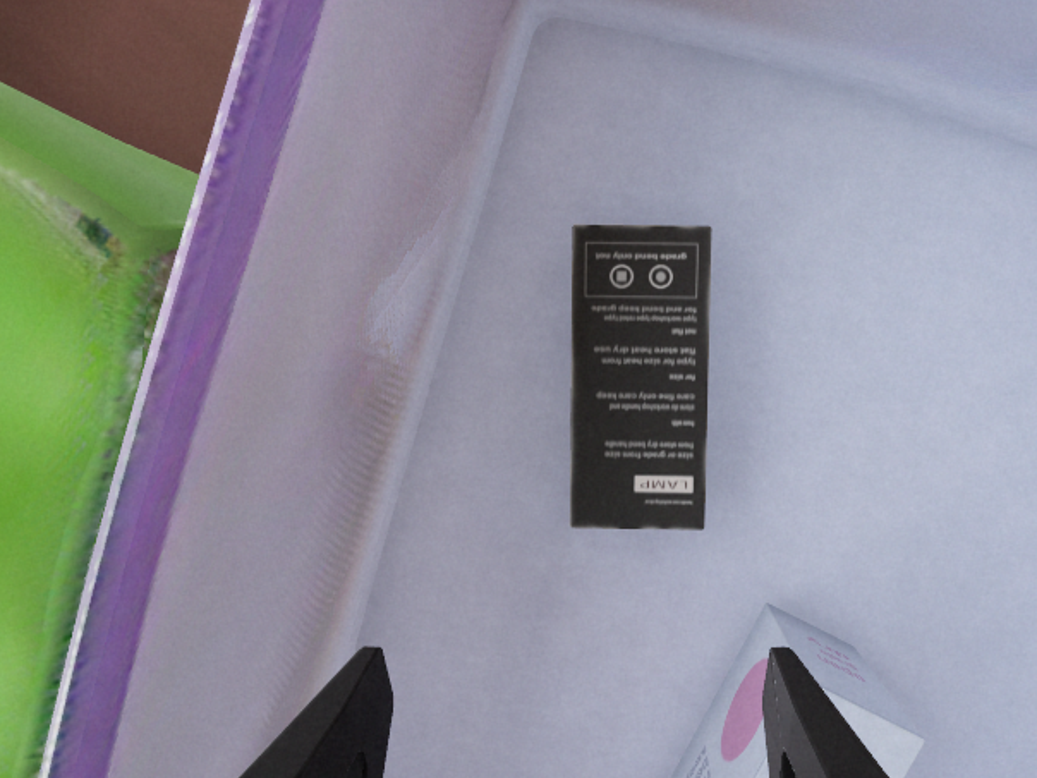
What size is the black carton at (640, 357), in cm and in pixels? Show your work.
True size ≈ 8.2 cm
Edge pixels: (638, 528), (642, 225)
Size in the image = √((642 - 638)² + (528 - 225)²) = 303 px
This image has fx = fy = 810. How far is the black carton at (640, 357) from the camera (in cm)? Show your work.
Distance = focal length × true size / size in the image = 810 × 8.2 / 303 = 21.9 cm
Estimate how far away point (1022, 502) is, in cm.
25.9
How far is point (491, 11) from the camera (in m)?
0.201
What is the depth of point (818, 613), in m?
0.263
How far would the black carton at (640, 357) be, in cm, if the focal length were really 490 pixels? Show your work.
Distance = focal length × true size / size in the image = 490 × 8.2 / 303 = 13.3 cm
